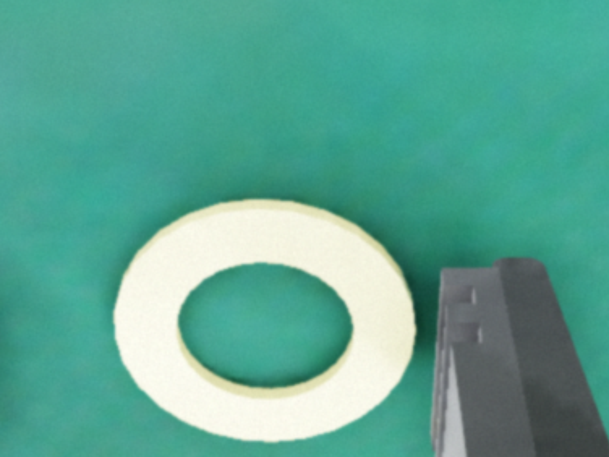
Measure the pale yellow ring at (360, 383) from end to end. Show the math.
Physical size ≈ 2.3 cm
Edges: (115, 320), (414, 320)
Size in the image = 414 - 115 = 299 px
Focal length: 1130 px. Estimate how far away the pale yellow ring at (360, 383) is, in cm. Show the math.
Distance = focal length · physical size / size in the image = 1130 · 2.3 / 299 = 8.7 cm
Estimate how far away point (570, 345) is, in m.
0.073
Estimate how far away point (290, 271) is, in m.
0.088
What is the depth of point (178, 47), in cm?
7.7
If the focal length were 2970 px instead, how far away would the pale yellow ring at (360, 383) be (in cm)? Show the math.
Distance = focal length · physical size / size in the image = 2970 · 2.3 / 299 = 22.8 cm
